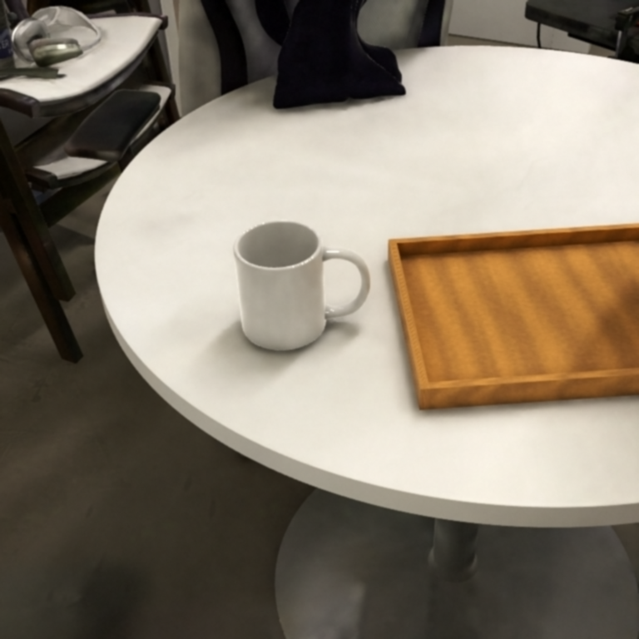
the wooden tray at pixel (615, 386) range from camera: 30.5 in
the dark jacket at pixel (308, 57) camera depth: 47.1 in
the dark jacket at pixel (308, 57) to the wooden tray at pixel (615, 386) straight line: 25.4 in
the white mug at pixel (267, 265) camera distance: 34.4 in
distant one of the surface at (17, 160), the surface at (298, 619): The surface at (17, 160)
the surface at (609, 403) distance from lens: 30.6 in
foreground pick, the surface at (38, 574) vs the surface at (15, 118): The surface at (38, 574)
